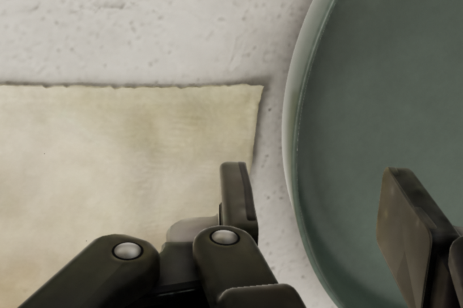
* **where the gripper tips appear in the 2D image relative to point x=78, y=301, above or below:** Above.
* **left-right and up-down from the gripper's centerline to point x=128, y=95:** 5.7 centimeters left / 0.3 centimeters up.
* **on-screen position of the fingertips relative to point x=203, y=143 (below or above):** Below.
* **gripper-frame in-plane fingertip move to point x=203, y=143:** 2.9 centimeters left / 1.9 centimeters down.
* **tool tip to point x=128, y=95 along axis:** 7.3 centimeters.
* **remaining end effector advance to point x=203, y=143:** 8.2 centimeters.
